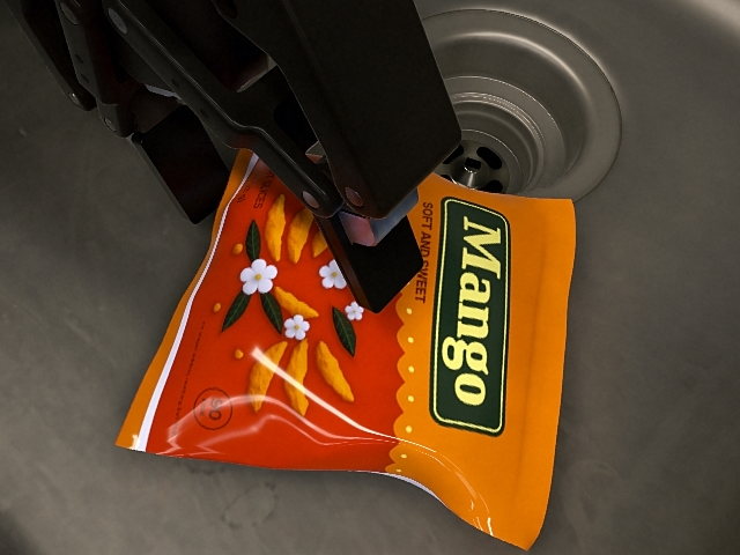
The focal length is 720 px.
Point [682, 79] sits 0.33 metres from the camera.
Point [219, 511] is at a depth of 0.23 metres.
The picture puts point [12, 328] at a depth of 0.25 metres.
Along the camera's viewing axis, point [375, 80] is 0.13 metres out.
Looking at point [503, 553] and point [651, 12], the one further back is point [651, 12].
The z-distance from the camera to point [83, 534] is 0.22 metres.
